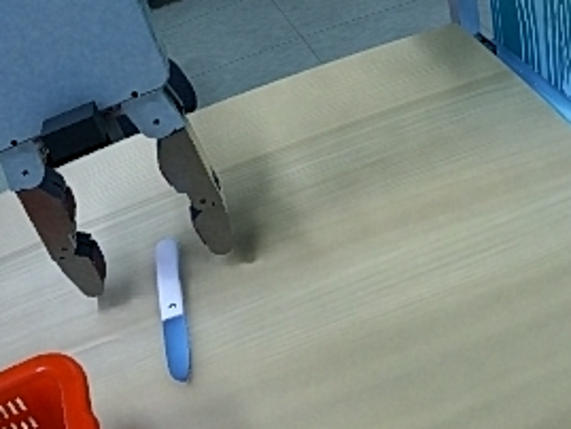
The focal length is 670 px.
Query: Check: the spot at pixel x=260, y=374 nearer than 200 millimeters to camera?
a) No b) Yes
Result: a
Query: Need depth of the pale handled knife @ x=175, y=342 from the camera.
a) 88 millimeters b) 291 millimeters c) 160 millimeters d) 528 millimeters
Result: d
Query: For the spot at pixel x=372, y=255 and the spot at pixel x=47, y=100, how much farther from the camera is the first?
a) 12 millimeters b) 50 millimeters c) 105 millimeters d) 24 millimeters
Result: c
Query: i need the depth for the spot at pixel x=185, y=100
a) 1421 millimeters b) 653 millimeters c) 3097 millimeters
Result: a
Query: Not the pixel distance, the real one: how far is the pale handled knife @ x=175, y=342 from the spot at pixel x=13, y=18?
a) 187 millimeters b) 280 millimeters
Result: b
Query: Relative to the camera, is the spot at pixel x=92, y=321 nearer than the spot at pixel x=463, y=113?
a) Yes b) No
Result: a
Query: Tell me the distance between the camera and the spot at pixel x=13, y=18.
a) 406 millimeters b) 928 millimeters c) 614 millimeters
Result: a
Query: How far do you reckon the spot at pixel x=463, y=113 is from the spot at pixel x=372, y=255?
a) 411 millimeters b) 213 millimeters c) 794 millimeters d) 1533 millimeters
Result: b
